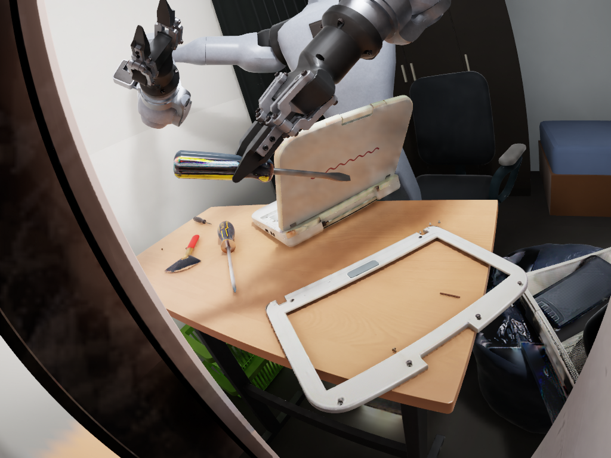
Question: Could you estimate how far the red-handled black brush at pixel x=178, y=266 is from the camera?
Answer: around 573 millimeters

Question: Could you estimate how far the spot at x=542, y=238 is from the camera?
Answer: around 1474 millimeters

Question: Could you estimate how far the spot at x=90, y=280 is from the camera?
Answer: around 206 millimeters

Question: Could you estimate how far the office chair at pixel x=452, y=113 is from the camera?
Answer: around 1447 millimeters

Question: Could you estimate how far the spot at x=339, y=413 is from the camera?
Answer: around 1014 millimeters

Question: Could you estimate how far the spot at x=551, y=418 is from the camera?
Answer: around 377 millimeters

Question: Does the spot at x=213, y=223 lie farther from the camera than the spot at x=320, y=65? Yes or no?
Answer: yes

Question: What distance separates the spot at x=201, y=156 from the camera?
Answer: around 275 millimeters

